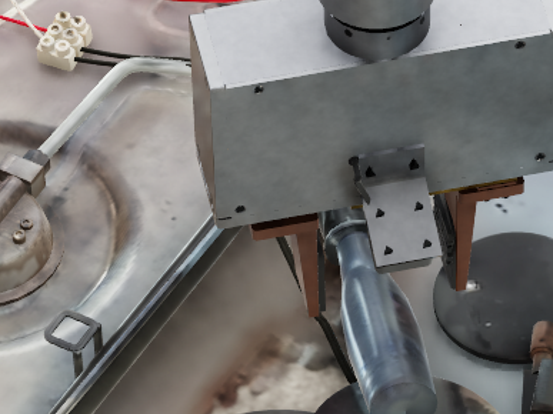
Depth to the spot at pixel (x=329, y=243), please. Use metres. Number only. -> 2.29
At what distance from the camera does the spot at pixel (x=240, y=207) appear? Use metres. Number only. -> 2.10
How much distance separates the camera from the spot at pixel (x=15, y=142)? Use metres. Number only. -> 2.33
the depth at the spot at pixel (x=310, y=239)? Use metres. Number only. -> 2.14
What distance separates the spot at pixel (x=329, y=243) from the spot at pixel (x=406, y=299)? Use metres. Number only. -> 0.05
